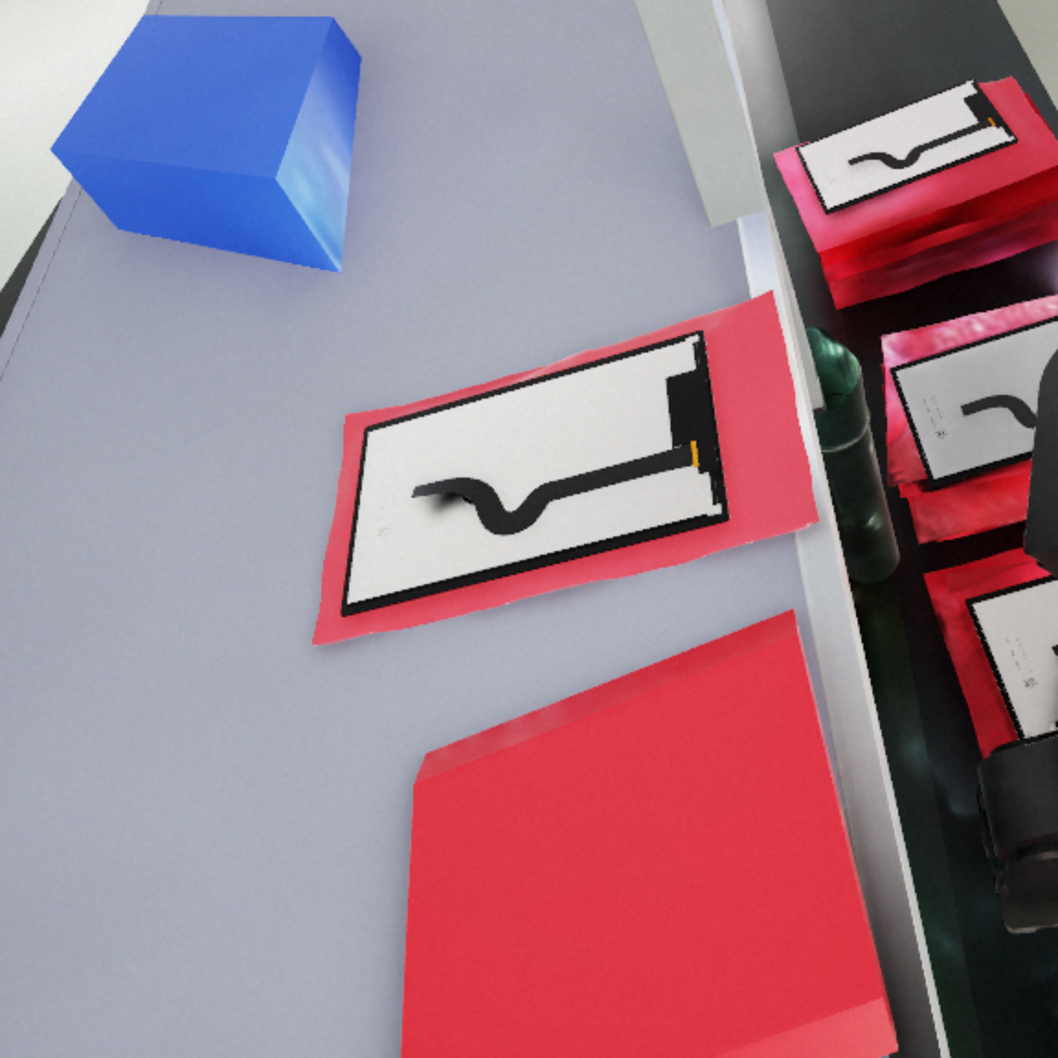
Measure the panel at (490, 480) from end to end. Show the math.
Actual span ≈ 22.6 cm
Edges: (352, 515), (716, 425)
Apparent span = √((716 − 352)² + (515 − 425)²) = 375 px
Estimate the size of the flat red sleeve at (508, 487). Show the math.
Actual span ≈ 28.9 cm
Edges: (328, 538), (797, 407)
Apparent span = √((797 − 328)² + (538 − 407)²) = 487 px
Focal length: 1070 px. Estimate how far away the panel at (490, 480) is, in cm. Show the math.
Distance from the camera = focal length × actual span / apparent span = 1070 × 22.6 / 375 = 64.5 cm
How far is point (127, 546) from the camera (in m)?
0.713
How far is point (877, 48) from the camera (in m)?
1.569
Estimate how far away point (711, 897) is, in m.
0.439
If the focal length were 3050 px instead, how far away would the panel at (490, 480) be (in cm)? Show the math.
Distance from the camera = focal length × actual span / apparent span = 3050 × 22.6 / 375 = 183.8 cm
